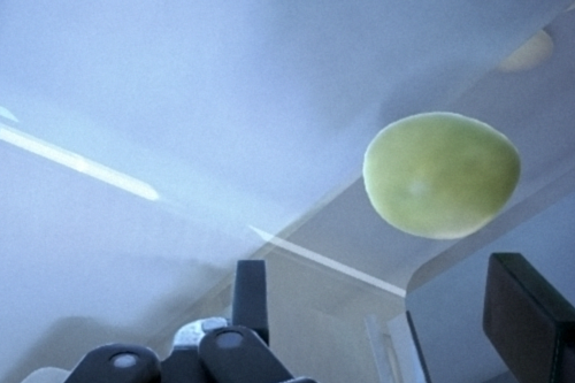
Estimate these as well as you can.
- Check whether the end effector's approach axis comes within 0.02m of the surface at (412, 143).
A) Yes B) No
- B
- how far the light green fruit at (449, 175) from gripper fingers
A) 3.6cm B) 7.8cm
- A
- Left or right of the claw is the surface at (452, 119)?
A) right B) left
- A
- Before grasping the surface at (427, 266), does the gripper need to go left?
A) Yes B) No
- B
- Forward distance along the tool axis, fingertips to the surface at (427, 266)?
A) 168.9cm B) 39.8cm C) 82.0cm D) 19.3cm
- B
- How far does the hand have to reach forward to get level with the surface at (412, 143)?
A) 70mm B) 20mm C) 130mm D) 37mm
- B
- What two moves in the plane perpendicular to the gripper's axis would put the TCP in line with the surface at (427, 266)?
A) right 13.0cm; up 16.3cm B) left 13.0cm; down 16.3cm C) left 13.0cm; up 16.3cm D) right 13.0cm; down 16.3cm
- D
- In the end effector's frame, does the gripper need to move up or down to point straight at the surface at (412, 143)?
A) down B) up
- B
